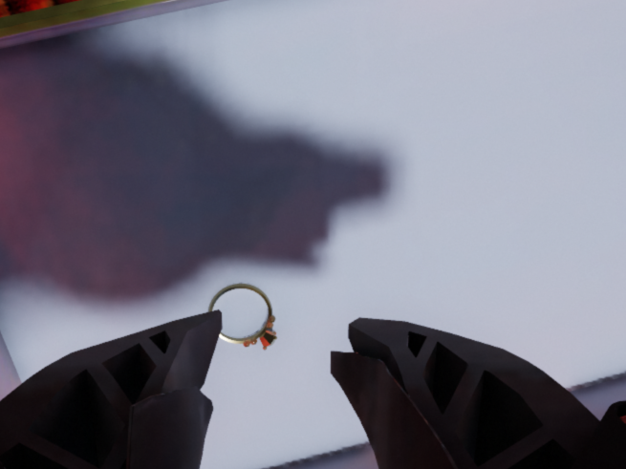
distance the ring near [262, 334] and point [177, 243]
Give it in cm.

3.9 cm

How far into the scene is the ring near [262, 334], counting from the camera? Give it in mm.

173 mm

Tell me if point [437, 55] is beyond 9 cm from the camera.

yes

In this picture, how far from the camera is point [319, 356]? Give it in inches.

7.1 in

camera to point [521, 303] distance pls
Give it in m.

0.186 m

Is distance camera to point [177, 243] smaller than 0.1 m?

no

